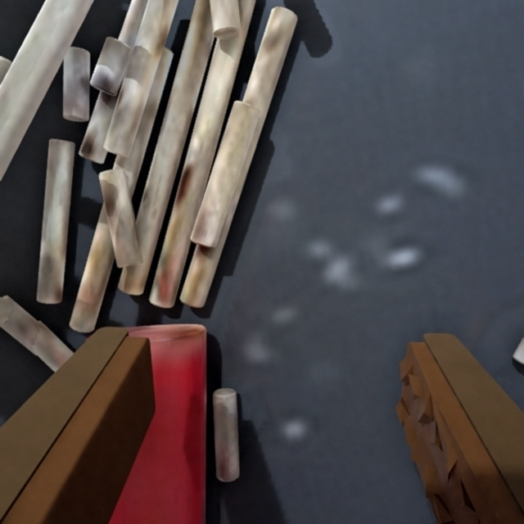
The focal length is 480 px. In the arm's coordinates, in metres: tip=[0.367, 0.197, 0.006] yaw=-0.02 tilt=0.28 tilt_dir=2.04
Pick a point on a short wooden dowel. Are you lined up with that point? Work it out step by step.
Short wooden dowel: at (228, 418)
Spot straight below the gripper: (297, 328)
Offset right in the picture ≈ -0.014 m
Offset up in the picture ≈ -0.018 m
Picture right, in the arm's axes = (cos(yaw), sin(yaw)) = (cos(-0.02), sin(-0.02)) = (1.000, -0.020)
Picture up, in the arm's axes = (-sin(yaw), cos(yaw)) = (0.020, 1.000)
Move = offset right × picture right + offset up × picture up = -0.014 × (1.000, -0.020) + (-0.018) × (0.020, 1.000) = (-0.014, -0.018) m
New position = tip + move = (0.367, 0.197) + (-0.014, -0.018) = (0.353, 0.179) m
Length of the move = √((-0.014)² + (-0.018)²) = 0.023 m
Lined up (within 0.02 m)? 0.023 ≥ 0.02, so no
